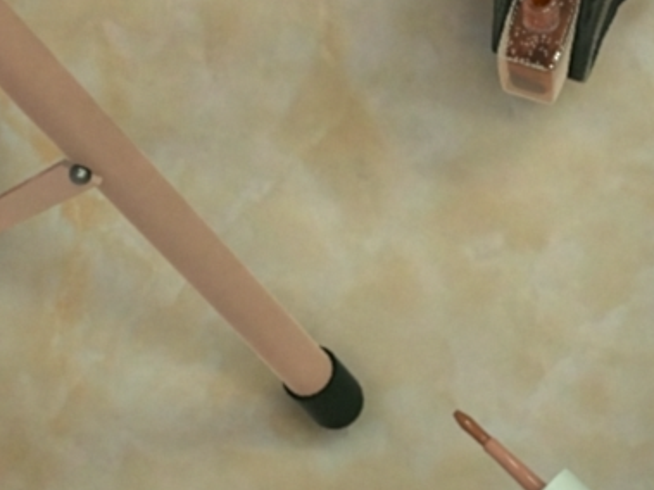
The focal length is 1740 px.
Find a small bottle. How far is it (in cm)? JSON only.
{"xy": [530, 38], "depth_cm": 55.8}
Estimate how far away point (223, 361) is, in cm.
57.5
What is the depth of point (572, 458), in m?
0.559
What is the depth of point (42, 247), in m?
0.593
